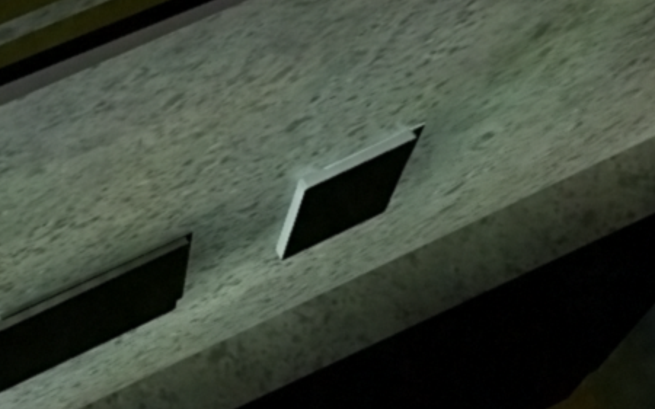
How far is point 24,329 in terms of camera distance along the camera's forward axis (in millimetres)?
1114

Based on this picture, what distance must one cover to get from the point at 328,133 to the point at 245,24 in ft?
0.662

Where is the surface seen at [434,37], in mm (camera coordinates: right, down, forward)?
(51, -80, 1046)

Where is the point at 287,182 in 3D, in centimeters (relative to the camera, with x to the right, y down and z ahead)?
(-2.1, -1.1, 114.2)

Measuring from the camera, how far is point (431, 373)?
1763 millimetres

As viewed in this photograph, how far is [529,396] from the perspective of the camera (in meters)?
2.148

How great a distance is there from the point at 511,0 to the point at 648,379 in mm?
1174

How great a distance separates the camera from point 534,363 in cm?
198.3

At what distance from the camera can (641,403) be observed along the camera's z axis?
7.273 feet

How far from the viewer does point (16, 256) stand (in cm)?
102.8

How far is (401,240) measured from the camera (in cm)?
138.4

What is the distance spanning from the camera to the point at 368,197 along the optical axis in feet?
4.014

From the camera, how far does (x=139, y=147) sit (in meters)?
0.977

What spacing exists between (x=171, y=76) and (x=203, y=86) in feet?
0.108

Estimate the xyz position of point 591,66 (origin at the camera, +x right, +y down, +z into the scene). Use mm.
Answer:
(150, -78, 1237)
